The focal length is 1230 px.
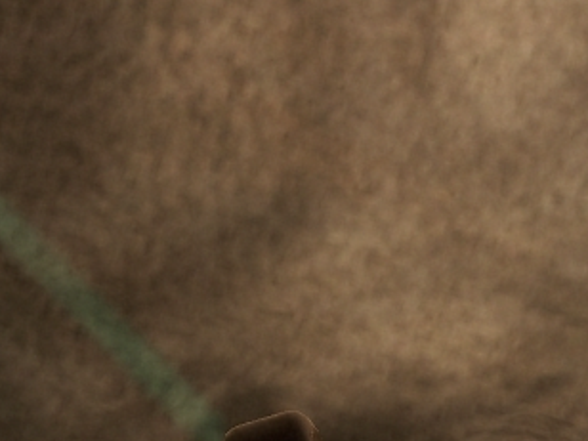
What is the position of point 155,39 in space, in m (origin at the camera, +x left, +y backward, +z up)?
(0.029, -0.269, 0.038)

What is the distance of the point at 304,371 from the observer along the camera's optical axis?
0.877ft

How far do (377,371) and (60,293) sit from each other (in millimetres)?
71

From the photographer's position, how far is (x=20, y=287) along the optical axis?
27.2cm

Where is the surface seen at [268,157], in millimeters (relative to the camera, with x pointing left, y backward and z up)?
(5, -268, 13)

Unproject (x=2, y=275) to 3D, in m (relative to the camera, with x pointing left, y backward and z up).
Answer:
(0.063, -0.272, -0.012)

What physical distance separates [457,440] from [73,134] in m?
0.106

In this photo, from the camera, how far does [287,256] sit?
26.8 cm

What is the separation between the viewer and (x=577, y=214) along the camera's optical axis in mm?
264

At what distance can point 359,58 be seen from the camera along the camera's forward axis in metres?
0.267

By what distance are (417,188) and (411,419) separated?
50mm

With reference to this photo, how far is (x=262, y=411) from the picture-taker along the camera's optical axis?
0.268 m

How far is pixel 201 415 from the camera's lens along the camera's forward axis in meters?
0.269

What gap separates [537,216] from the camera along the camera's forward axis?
0.264m

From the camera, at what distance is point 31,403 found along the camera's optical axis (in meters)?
0.271
